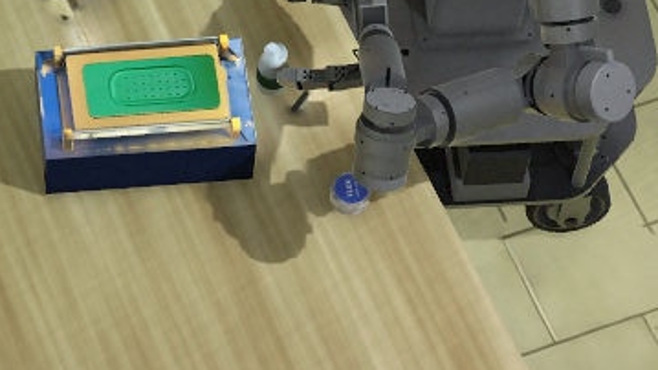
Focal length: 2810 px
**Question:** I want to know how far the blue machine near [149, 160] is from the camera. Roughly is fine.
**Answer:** 3.5 m.

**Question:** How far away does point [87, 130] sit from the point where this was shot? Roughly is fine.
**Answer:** Its depth is about 3.5 m.

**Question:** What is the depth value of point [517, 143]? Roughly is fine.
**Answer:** Depth: 4.2 m.

